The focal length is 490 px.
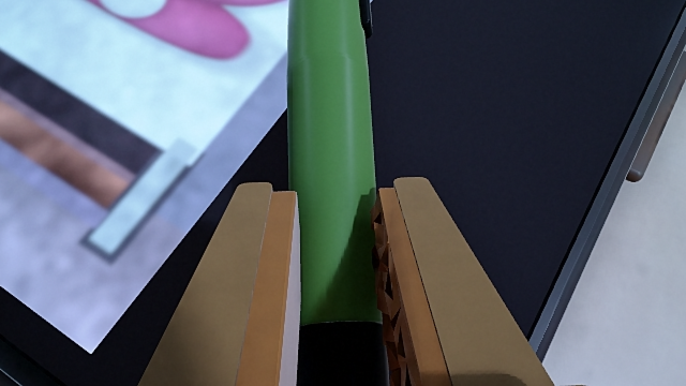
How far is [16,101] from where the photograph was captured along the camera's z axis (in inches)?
4.21

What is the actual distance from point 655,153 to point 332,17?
0.315ft

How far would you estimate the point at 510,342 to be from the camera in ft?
0.121

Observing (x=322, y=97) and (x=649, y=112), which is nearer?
(x=322, y=97)

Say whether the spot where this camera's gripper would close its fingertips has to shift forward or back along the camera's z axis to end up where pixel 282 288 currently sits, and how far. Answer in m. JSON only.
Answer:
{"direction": "back", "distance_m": 0.020}

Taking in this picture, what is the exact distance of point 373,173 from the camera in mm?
69

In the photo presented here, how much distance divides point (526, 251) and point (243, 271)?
68 mm

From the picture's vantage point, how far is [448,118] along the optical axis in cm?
10.7

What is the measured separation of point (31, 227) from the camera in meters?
0.096

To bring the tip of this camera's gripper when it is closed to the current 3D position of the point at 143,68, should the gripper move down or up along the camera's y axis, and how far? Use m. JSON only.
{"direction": "up", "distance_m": 0.033}

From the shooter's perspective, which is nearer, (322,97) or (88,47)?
(322,97)

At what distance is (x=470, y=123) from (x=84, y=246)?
83 mm

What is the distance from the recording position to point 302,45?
73mm

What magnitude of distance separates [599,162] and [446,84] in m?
0.037

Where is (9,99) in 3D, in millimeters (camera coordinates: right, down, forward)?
(-73, -21, 107)

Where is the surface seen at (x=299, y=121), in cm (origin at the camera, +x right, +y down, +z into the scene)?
(-0.6, -1.0, 6.9)

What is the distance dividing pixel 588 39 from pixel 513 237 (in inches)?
2.16

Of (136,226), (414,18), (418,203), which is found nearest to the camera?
(418,203)

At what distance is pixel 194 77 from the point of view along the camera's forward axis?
0.361 feet

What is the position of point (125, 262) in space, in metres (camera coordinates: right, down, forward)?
(-0.042, 0.013, 0.094)

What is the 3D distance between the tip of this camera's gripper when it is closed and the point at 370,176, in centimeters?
0.9

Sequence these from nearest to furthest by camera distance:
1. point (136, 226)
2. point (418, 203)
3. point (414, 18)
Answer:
1. point (418, 203)
2. point (136, 226)
3. point (414, 18)

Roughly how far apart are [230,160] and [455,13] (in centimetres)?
6.4

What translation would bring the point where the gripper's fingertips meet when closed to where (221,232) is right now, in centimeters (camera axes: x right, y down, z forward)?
(-1.2, 0.0, -1.3)

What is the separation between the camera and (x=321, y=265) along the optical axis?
6.0 centimetres

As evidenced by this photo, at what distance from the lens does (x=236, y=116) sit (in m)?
0.106

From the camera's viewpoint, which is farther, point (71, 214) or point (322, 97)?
point (71, 214)
